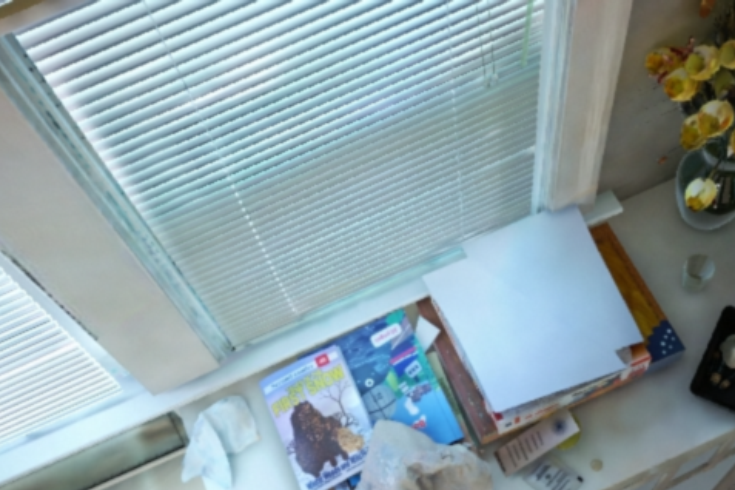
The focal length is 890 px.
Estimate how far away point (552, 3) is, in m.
1.105
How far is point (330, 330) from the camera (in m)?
1.545
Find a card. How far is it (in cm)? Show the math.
Position in the image: (566, 427)
Edge pixels: (499, 465), (572, 417)
Size in pixels = sqrt((572 - 499)^2 + (465 - 417)^2) = 87 px
Real size: about 15.0 cm
Depth = focal length * real size / size in pixels = 890 * 15.0 / 87 = 153.4 cm
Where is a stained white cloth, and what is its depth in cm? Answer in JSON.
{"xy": [432, 476], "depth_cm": 142.1}
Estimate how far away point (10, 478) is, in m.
1.514
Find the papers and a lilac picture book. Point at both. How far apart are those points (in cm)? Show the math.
Papers: at (520, 321), depth: about 144.6 cm
Lilac picture book: at (328, 402), depth: about 149.3 cm
Gap across the image: about 34.1 cm
Depth gap = 149.3 - 144.6 = 4.7 cm
Straight-line distance = sqrt(gap across the image^2 + depth gap^2) = sqrt(34.1^2 + 4.7^2) = 34.4 cm
